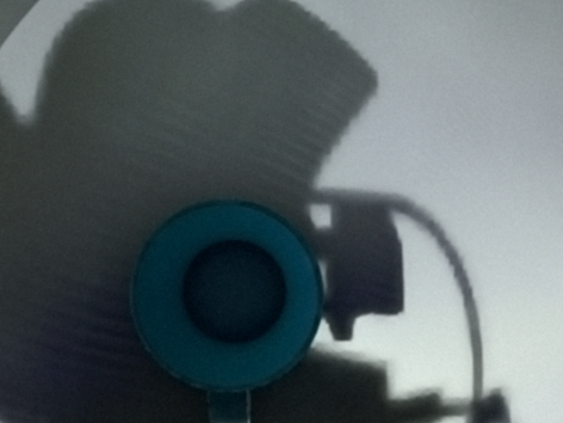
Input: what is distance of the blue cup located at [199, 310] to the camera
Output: Approximately 13.7 centimeters
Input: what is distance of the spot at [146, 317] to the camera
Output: Approximately 10.2 centimeters
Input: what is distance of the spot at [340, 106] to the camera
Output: Approximately 16.1 centimeters
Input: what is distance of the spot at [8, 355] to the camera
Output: Approximately 12.7 centimeters
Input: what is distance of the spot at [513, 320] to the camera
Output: Approximately 14.7 centimeters
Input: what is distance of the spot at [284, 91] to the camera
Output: Approximately 16.1 centimeters
